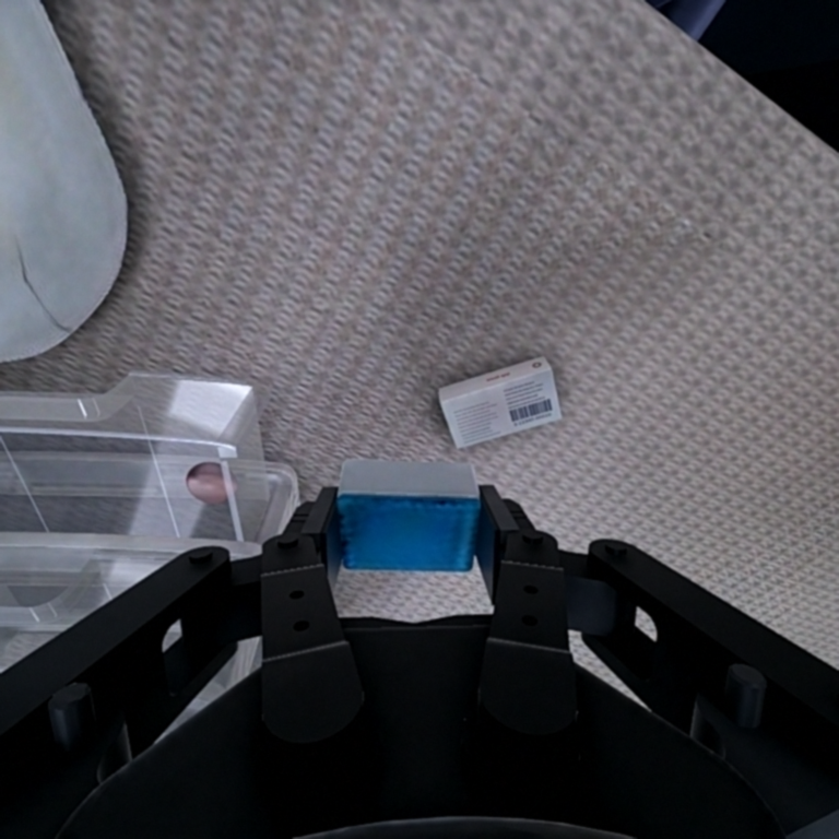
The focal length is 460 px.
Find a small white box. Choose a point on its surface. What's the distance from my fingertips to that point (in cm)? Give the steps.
Where the fingertips would meet: pixel (408, 518), depth ~ 15.3 cm
Small white box: pixel (523, 385), depth ~ 22.4 cm
Forward = object depth - fingertip depth = 22.4 - 15.3 = 7.1 cm
Right of the fingertips ~ 5.4 cm
Down from the fingertips ~ -4.9 cm
Straight-line distance = sqrt(forward**2 + right**2 + down**2) = sqrt(7.1**2 + 5.4**2 + (-4.9)**2) = 10.2 cm
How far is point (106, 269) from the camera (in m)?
0.193
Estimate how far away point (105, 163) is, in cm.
17.3
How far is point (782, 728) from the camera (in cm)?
6.9
